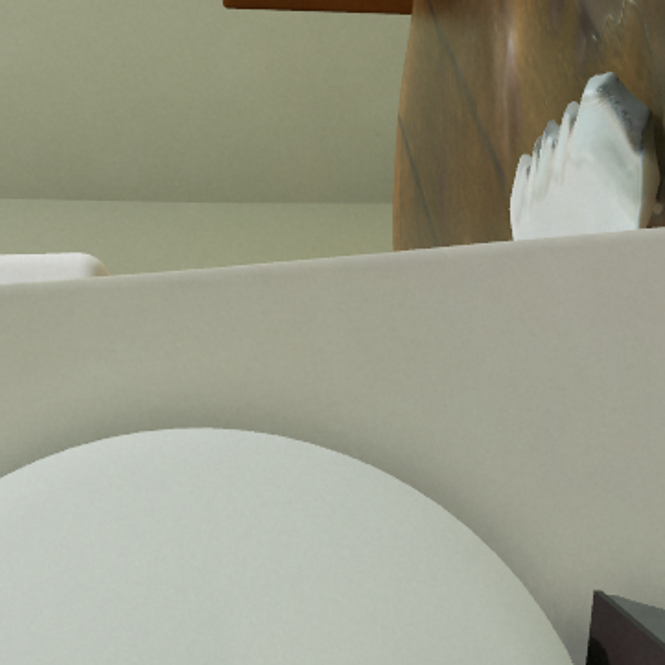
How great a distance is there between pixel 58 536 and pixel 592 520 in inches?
2.26

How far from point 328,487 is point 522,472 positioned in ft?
0.11

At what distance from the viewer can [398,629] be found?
11.0 centimetres

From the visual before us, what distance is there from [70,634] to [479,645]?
3.2 cm

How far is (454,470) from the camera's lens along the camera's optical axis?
0.14m

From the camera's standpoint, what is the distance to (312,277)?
0.16 meters

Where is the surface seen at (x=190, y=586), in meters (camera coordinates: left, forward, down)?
(0.011, 0.110, 0.020)

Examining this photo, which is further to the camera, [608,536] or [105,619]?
[608,536]

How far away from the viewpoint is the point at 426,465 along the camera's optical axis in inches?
5.70

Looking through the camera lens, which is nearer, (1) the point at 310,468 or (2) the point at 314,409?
(1) the point at 310,468

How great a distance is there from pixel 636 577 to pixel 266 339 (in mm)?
45

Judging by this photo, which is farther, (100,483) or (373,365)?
(373,365)

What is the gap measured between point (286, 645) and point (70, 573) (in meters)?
0.02

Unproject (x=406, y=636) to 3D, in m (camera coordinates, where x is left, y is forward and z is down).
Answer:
(-0.006, 0.110, 0.023)

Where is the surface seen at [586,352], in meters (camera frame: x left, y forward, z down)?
(-0.028, 0.155, 0.002)

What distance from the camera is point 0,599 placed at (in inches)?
4.28

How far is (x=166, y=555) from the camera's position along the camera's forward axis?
4.40 inches

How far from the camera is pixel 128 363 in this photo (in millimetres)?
147

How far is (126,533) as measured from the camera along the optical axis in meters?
0.11

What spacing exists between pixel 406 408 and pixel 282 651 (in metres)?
0.04

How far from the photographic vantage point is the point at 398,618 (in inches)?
4.36
